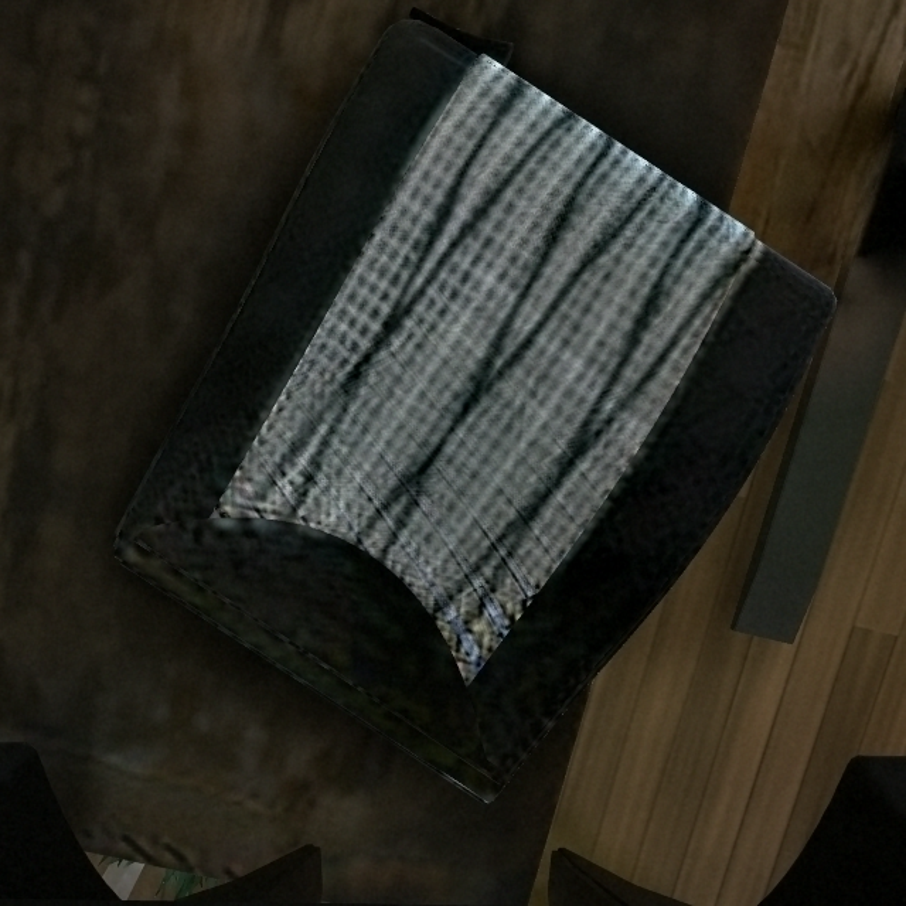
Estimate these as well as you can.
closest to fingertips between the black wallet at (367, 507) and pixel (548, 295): The black wallet at (367, 507).
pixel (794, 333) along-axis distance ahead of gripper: 2.3cm.
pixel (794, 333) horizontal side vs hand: Right.
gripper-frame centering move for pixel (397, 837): Left: 0.9cm and down: 1.8cm.
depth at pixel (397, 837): 17.6cm.
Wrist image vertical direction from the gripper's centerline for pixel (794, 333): Up.
